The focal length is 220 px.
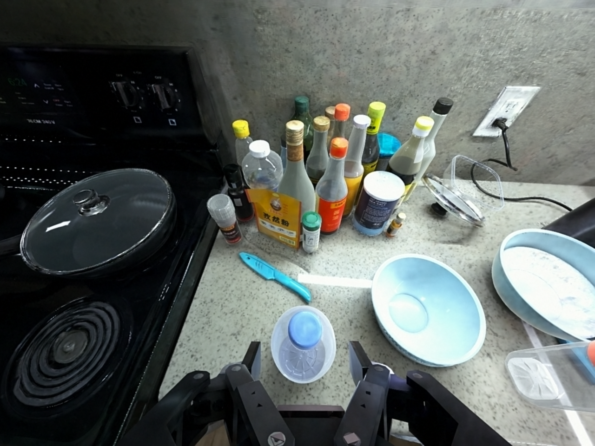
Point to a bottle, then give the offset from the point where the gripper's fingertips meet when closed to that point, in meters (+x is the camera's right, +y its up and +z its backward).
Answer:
(409,151), offset (0.222, 0.248, -0.272)

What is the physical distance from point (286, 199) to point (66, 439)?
0.473m

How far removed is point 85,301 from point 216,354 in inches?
10.55

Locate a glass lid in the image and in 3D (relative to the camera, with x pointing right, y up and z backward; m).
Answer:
(134, 212), at (-0.314, 0.021, -0.420)

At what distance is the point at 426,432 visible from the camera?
107 mm

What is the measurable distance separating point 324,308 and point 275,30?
0.558 m

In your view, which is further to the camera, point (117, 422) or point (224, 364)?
point (224, 364)

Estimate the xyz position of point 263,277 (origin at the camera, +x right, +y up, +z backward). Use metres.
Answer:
(-0.076, -0.123, -0.491)

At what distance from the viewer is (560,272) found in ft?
1.473

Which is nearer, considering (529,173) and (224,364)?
(224,364)

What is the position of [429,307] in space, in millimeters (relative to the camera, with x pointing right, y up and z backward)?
(267, -170, -439)

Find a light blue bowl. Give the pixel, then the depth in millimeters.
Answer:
(429,298), 444 millimeters

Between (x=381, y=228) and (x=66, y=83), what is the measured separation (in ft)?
2.424

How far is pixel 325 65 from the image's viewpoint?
1.510 ft

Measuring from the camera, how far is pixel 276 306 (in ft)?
1.486

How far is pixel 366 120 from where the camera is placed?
1.276 feet

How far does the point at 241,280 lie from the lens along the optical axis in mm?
487

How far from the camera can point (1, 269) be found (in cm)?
45.2

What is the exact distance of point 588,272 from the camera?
430 millimetres

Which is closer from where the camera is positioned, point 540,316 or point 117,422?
point 117,422
